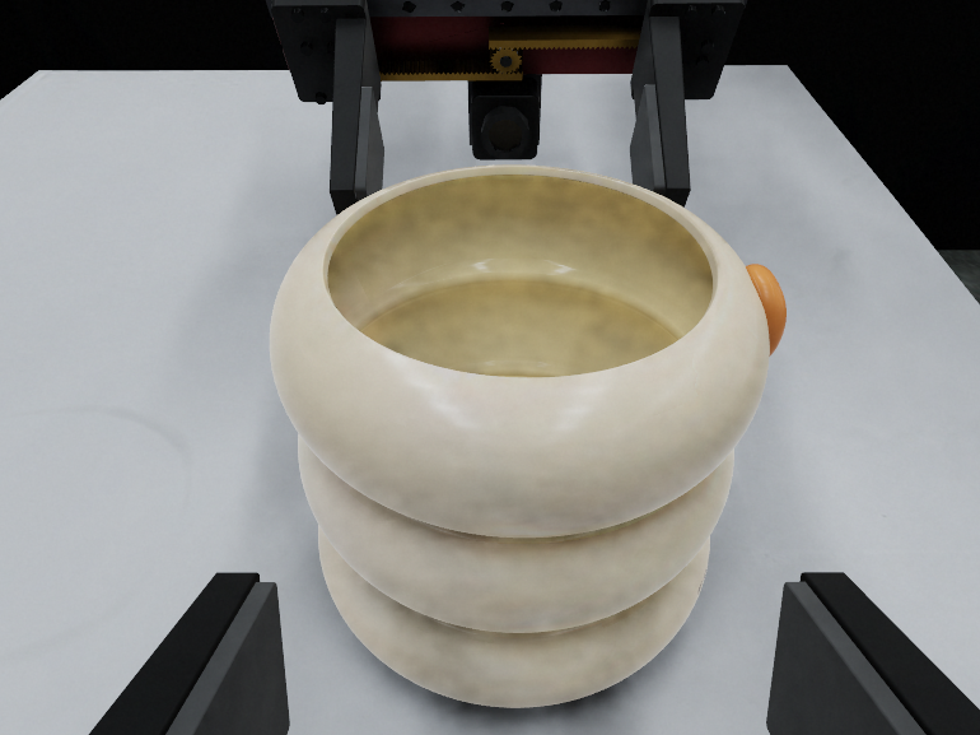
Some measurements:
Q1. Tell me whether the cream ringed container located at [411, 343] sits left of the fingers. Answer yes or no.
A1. Yes

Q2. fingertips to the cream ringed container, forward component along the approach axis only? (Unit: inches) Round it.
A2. 4 inches

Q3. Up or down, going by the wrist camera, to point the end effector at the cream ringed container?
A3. Up

